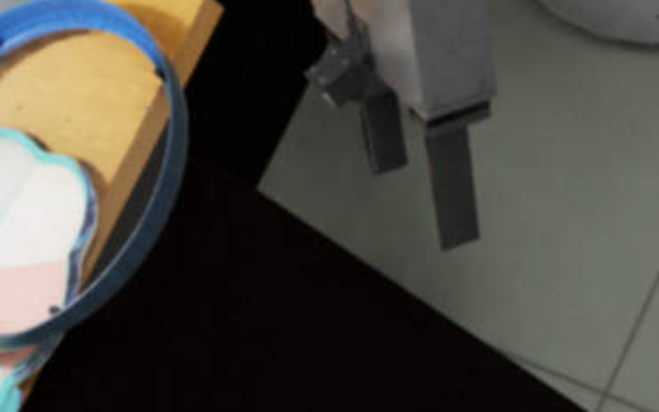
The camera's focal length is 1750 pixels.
spatial distance the surface at (x=231, y=290) to the surface at (x=231, y=93) (m): 1.06
the surface at (x=80, y=295) distance from viewpoint (m): 1.10
closer one (the surface at (x=231, y=290), the surface at (x=407, y=13)): surface at (x=407, y=13)
the surface at (x=231, y=93) depth (from camera) (m): 2.41
the surface at (x=132, y=389) distance from lens (m): 1.32
range the surface at (x=80, y=295) to the surface at (x=311, y=253) (m): 0.36
